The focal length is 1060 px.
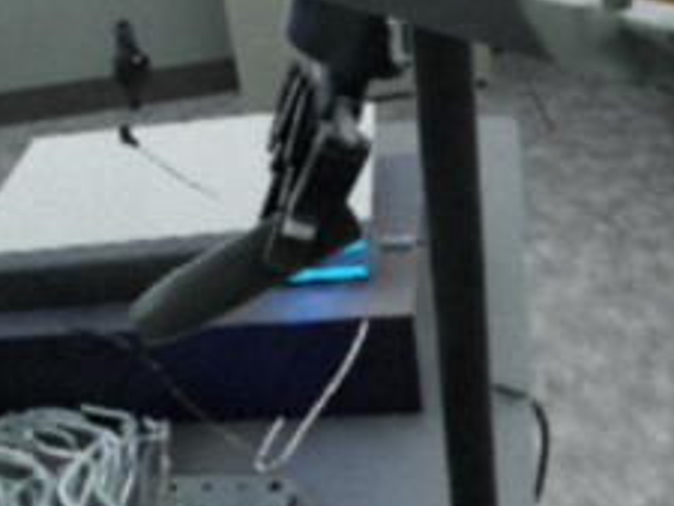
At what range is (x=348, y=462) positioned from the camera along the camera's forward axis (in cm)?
78.5

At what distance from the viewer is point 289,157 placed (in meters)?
0.606

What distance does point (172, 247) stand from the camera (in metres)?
0.836

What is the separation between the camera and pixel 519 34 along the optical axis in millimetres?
374

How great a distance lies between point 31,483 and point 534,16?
1.772ft

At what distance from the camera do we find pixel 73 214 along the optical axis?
0.908 m

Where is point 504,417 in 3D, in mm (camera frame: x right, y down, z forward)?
(129, 127, 810)

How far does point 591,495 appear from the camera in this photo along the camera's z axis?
2135 millimetres

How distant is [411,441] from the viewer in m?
0.798

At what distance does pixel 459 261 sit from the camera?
1.647 ft

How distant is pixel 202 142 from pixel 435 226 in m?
0.549

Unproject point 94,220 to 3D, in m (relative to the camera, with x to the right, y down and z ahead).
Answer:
(-0.203, -0.027, 0.892)
